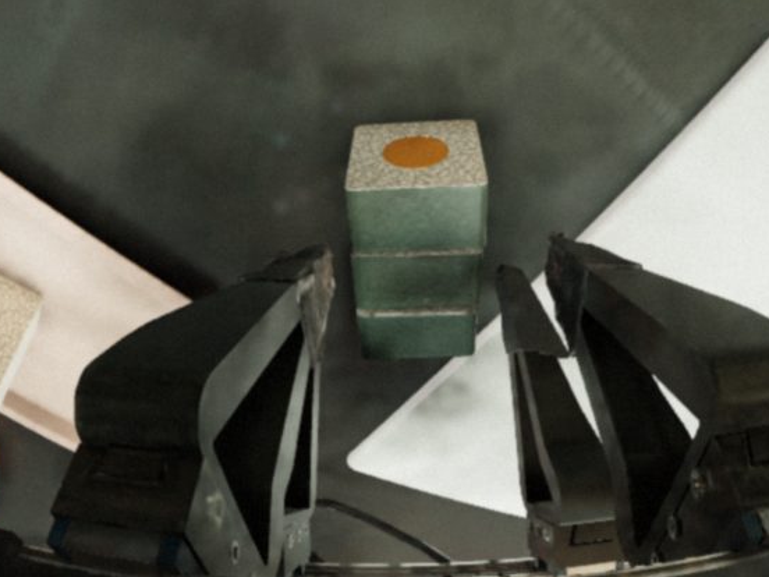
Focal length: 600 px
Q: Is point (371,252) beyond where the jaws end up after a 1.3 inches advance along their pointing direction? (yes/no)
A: No.
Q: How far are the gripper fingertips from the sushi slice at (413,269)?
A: About 0.9 inches straight-line.
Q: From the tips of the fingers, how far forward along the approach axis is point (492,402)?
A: 2.1 inches more.
